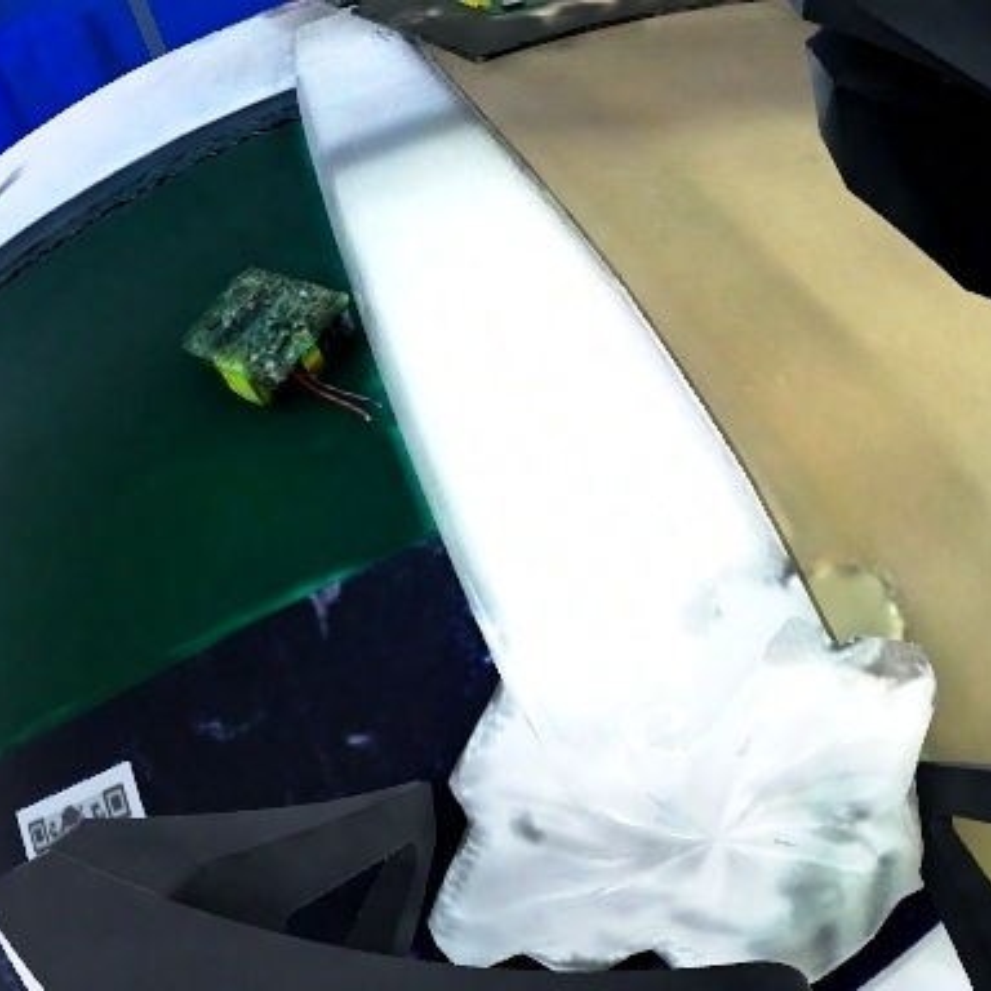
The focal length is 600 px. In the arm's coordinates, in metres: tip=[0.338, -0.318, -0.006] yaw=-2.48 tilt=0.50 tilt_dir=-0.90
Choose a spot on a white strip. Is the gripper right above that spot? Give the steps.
White strip: pixel (550, 507)
Where the gripper would land: (673, 810)
Error right in the picture ~ -0.027 m
Error up in the picture ~ 0.063 m
Picture right, in the arm's axes = (cos(yaw), sin(yaw)) = (cos(-2.48), sin(-2.48)) = (-0.789, -0.614)
Picture up, in the arm's axes = (-sin(yaw), cos(yaw)) = (0.614, -0.789)
Move = error right * picture right + error up * picture up = -0.027 * (-0.789, -0.614) + 0.063 * (0.614, -0.789) = (0.060, -0.033) m
Goal = tip + move = (0.338, -0.318) + (0.060, -0.033) = (0.398, -0.351) m
Distance to move = sqrt(0.060**2 + (-0.033)**2) = 0.068 m
Lined up (within 0.02 m)? 0.068 >= 0.02, so no
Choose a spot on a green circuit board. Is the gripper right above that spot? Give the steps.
Green circuit board: pixel (264, 305)
Where the gripper would land: (673, 810)
Error right in the picture ~ -0.116 m
Error up in the picture ~ 0.128 m
Picture right, in the arm's axes = (cos(yaw), sin(yaw)) = (cos(-2.48), sin(-2.48)) = (-0.789, -0.614)
Picture up, in the arm's axes = (-sin(yaw), cos(yaw)) = (0.614, -0.789)
Move = error right * picture right + error up * picture up = -0.116 * (-0.789, -0.614) + 0.128 * (0.614, -0.789) = (0.170, -0.030) m
Goal = tip + move = (0.338, -0.318) + (0.170, -0.030) = (0.508, -0.348) m
Distance to move = sqrt(0.170**2 + (-0.030)**2) = 0.173 m
Lined up (within 0.02 m)? 0.173 >= 0.02, so no
